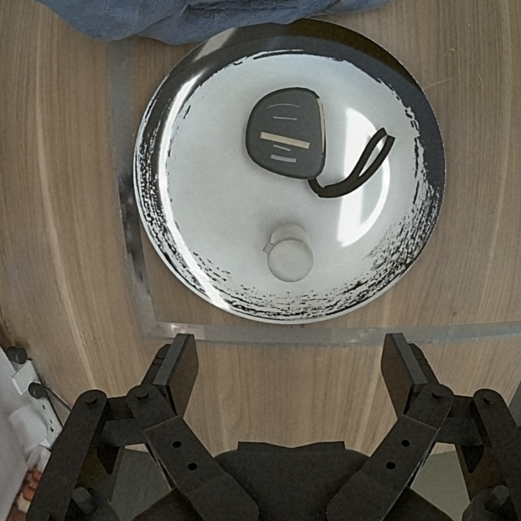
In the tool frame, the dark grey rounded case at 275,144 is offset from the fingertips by 0.9 centimeters left, 8.4 centimeters up and 12.1 centimeters forward.
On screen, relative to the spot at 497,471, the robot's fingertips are higher.
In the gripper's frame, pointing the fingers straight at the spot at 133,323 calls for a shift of 16.3 centimeters left and 9.1 centimeters down.
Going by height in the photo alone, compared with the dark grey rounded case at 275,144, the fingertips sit lower.
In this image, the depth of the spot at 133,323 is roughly 32.9 centimeters.
